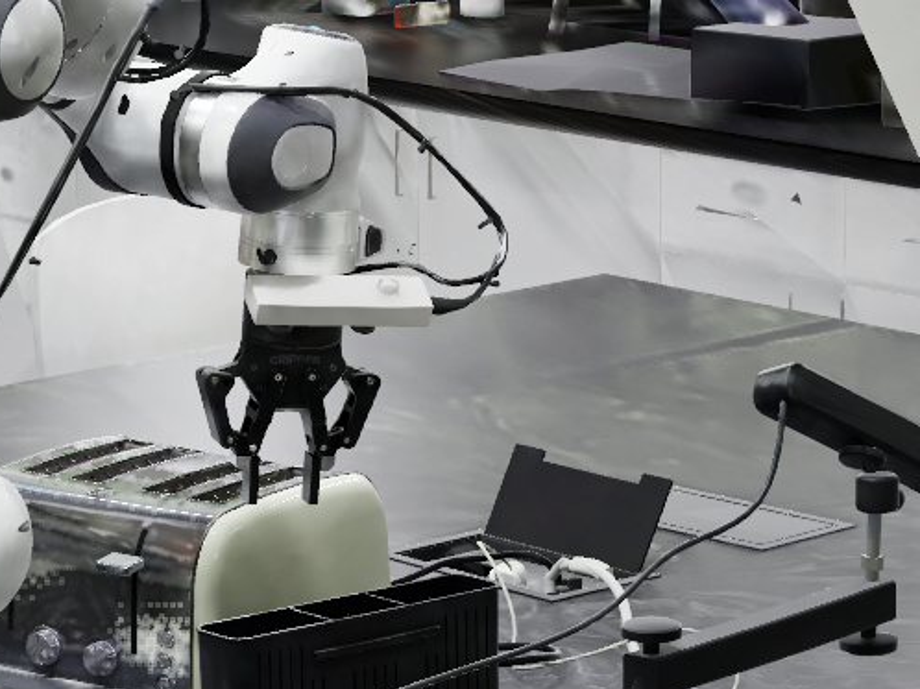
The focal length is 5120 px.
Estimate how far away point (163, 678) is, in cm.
396.1
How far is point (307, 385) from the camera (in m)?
3.79
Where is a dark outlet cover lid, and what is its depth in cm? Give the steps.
Location: (573, 523)
Edges: (566, 553), (588, 471)
Size in the image = √((588 - 566)² + (553 - 471)²) = 85 px
True size ≈ 7.6 cm
Depth = focal length · true size / size in the image = 5120 · 7.6 / 85 = 457.8 cm
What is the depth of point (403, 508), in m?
4.68
